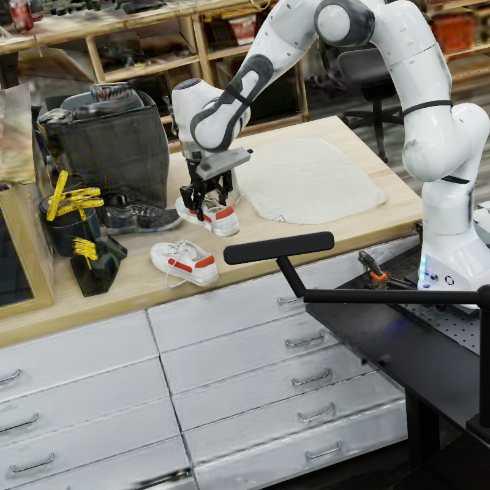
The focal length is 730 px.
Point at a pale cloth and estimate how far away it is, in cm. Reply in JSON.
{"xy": [297, 190], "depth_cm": 217.9}
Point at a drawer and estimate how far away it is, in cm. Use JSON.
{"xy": [292, 451], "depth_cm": 221.4}
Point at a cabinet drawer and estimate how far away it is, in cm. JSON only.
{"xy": [190, 316], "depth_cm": 187.7}
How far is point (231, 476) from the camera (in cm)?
218.2
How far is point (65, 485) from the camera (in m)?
2.007
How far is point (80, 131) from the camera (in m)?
2.008
